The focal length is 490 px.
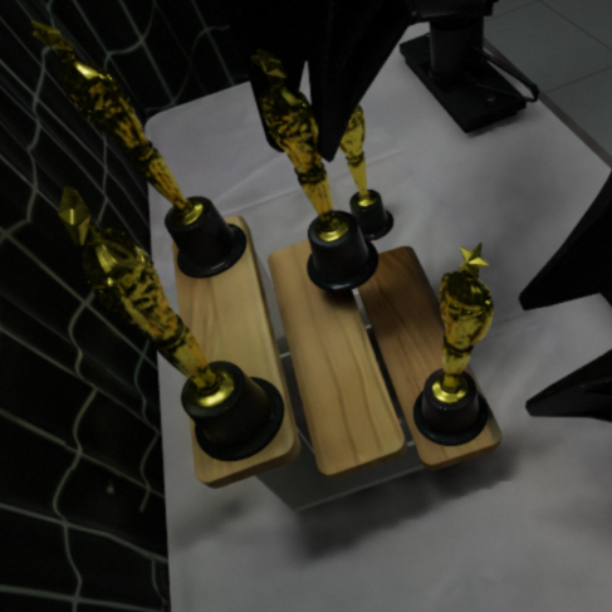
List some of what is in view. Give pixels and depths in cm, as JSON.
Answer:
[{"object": "gold trophy", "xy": [333, 251], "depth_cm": 31.8}]

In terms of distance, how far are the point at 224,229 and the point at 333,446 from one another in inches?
6.20

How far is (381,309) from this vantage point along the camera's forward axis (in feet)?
1.277

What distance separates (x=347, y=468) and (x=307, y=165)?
16.8 centimetres

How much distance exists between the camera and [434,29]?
60.3 centimetres

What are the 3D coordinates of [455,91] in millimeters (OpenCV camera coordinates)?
(185, -245, 619)

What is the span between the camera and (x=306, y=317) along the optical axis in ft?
1.170

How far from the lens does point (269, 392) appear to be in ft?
0.879

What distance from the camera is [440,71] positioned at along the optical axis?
63.0 cm

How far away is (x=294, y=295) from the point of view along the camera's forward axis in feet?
1.224

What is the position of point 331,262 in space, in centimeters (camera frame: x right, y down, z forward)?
(1.9, -2.3, 32.5)

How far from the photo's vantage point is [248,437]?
250 mm

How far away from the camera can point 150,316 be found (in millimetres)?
188

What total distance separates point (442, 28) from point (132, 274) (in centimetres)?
55.6

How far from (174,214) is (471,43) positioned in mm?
444
